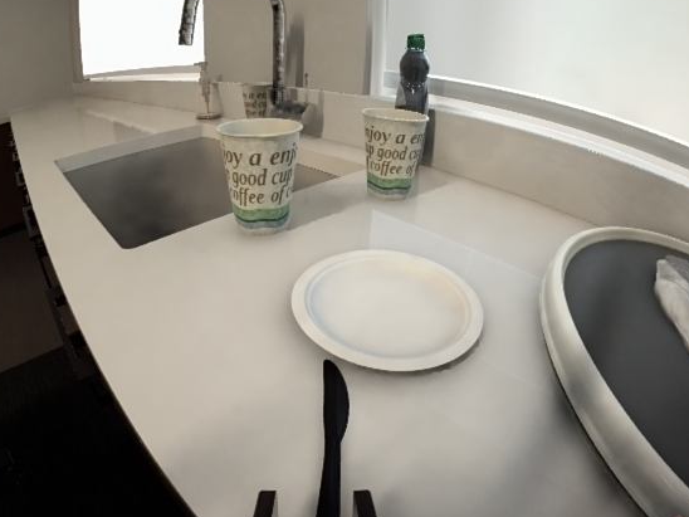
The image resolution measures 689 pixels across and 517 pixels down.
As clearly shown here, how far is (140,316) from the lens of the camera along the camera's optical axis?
26.8 cm

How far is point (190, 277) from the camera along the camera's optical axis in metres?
0.321

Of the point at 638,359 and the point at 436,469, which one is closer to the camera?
the point at 436,469

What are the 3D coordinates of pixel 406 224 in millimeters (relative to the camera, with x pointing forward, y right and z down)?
(442, 74, -40)

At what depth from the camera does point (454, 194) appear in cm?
54.3

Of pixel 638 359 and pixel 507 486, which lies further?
pixel 638 359

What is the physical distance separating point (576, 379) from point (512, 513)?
0.098 metres

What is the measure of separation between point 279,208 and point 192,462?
10.55 inches

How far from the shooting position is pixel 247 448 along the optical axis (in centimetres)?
18.6

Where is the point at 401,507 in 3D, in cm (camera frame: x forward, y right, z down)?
(16.2, 3.2, 12.5)

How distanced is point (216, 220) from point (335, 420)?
294 millimetres

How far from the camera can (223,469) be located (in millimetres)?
172

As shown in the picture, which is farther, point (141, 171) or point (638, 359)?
point (141, 171)

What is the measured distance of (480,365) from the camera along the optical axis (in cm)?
25.2

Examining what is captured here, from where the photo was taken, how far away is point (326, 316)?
28.8 cm

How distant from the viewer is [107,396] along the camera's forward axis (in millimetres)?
664

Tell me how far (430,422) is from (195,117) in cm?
108.4
